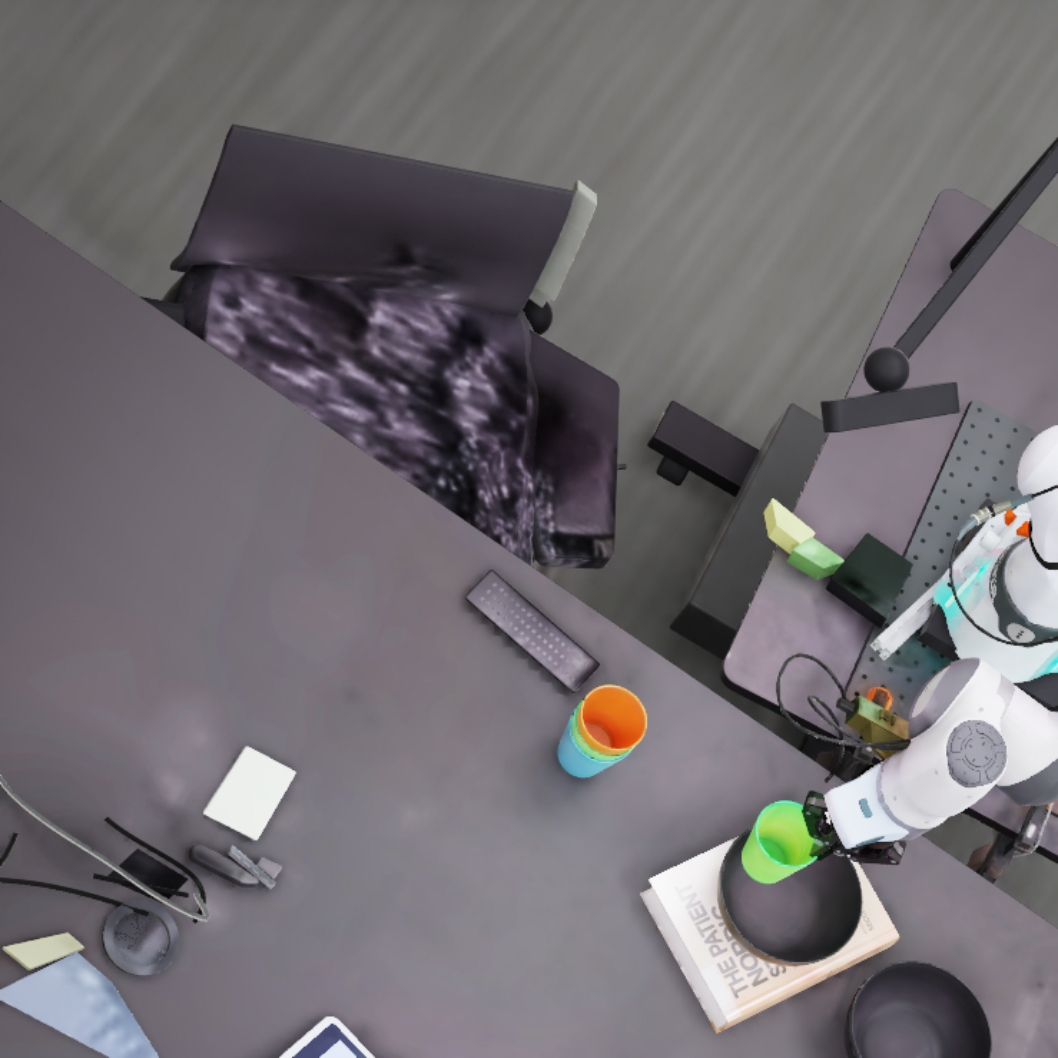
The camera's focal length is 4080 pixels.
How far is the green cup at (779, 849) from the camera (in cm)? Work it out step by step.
Physical size ≈ 7.4 cm
Edges: (761, 813), (791, 873)
Apparent size = √((791 - 761)² + (873 - 813)²) = 67 px
Depth = focal length × physical size / apparent size = 4080 × 7.4 / 67 = 450.6 cm
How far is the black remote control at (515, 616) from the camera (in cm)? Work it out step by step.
Physical size ≈ 16.7 cm
Edges: (477, 582), (586, 678)
Apparent size = √((586 - 477)² + (678 - 582)²) = 145 px
Depth = focal length × physical size / apparent size = 4080 × 16.7 / 145 = 469.9 cm
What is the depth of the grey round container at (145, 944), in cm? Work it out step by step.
Physical size ≈ 8.4 cm
Edges: (140, 900), (140, 976)
Apparent size = 976 - 900 = 76 px
Depth = focal length × physical size / apparent size = 4080 × 8.4 / 76 = 450.9 cm
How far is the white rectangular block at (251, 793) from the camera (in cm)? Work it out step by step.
Physical size ≈ 6.5 cm
Edges: (225, 778), (276, 808)
Apparent size = √((276 - 225)² + (808 - 778)²) = 59 px
Depth = focal length × physical size / apparent size = 4080 × 6.5 / 59 = 449.5 cm
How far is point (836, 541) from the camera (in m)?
4.870
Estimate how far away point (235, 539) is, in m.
4.620
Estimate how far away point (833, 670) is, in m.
4.808
